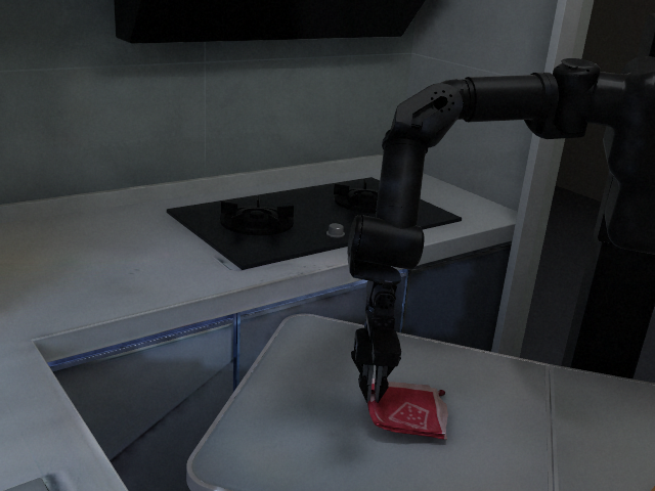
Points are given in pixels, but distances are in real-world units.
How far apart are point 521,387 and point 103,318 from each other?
0.860 metres

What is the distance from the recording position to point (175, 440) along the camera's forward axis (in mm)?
1582

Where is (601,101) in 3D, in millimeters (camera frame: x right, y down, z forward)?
(516, -271, 1319)

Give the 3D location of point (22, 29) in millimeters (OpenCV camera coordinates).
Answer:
(-714, -506, 1635)

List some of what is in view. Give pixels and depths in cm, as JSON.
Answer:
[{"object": "red cloth", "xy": [397, 415], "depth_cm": 130.3}]

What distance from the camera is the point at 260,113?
2108 mm

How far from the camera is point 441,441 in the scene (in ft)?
4.193

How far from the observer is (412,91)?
2.411m

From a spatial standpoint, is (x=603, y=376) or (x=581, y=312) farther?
(x=581, y=312)

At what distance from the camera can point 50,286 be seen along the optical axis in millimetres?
1465

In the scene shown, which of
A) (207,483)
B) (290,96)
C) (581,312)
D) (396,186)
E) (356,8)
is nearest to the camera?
(207,483)

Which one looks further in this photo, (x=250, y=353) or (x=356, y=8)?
(x=356, y=8)

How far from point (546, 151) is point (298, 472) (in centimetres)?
120.3

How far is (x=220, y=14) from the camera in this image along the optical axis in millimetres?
1761

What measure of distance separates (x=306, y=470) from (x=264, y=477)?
73mm

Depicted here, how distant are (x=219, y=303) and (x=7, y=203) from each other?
67.0 cm

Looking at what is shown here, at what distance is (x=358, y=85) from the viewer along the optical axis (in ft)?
7.528

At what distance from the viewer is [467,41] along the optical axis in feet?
7.142
